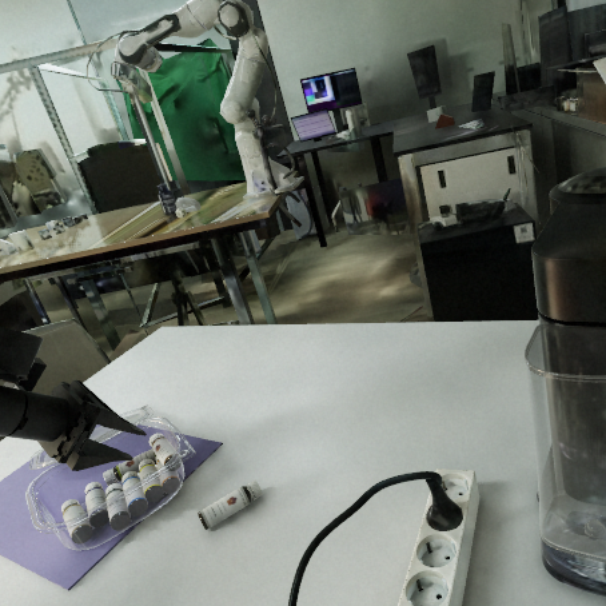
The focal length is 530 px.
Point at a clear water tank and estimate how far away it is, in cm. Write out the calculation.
Pixel: (582, 455)
Endpoints: (587, 328), (592, 558)
Apparent size = sqrt((592 - 587)^2 + (558 - 328)^2) = 230 px
Real size: about 20.1 cm
Depth = focal length * real size / apparent size = 530 * 20.1 / 230 = 46.3 cm
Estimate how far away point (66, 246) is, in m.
2.148
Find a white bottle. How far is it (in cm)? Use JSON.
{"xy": [214, 514], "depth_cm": 65.3}
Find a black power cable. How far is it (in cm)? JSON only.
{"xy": [342, 515], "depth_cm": 49.0}
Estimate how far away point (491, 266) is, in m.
2.249
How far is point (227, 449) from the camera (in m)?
0.801
